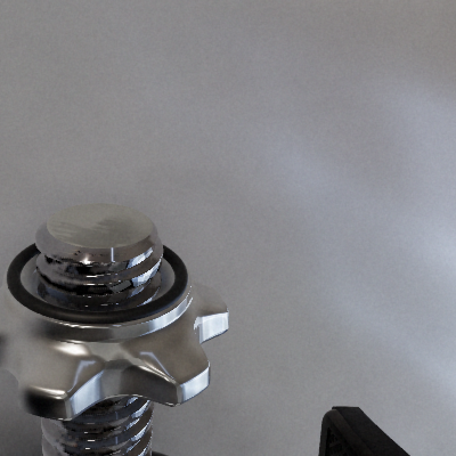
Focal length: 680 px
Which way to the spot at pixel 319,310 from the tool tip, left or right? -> Relative to my fingers, the spot at pixel 319,310 is on my right.
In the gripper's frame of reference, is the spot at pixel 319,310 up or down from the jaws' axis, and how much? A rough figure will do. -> In the gripper's frame, the vertical correction needed to align with the spot at pixel 319,310 is 3 cm down.
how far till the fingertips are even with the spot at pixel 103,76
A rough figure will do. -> Moving straight along its axis, the tool tip reaches the level of the spot at pixel 103,76 after 7 cm.
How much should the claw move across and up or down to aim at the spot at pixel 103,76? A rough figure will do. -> The sideways and vertical offset from the gripper's axis to the spot at pixel 103,76 is 1 cm to the left and 6 cm up.
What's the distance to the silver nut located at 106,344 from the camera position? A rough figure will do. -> The distance from the camera to the silver nut located at 106,344 is 12 cm.
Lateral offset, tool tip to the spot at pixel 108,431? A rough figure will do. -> Compared with the fingertips, the spot at pixel 108,431 sits off to the side by 1 cm to the left.
